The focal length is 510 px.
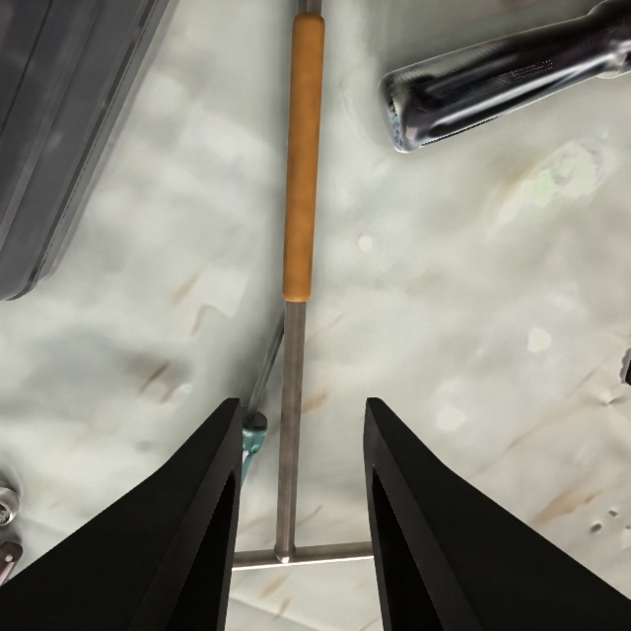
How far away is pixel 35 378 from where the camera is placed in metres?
0.21

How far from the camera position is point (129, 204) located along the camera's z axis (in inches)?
7.64

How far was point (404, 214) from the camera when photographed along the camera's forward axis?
7.80 inches

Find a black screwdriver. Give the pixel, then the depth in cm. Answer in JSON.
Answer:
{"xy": [494, 88], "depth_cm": 16.1}

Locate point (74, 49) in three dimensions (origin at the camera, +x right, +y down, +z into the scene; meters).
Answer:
(-0.063, -0.070, 0.135)

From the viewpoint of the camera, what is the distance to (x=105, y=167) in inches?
7.47

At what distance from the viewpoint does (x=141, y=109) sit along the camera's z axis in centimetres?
18.4

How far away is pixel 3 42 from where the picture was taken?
13.5 cm

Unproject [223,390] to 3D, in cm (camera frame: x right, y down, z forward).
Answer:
(-3.9, 3.2, 21.8)

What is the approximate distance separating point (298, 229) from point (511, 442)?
0.14 meters

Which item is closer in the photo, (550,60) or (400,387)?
(550,60)

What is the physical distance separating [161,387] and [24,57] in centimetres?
12.8

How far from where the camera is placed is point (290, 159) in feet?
0.58

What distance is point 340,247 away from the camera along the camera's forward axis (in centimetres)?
20.1

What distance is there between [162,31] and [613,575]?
1.025 feet

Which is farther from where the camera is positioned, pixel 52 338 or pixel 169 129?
pixel 52 338

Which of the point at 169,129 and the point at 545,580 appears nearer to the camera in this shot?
the point at 545,580

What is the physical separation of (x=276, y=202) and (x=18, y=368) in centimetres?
12.7
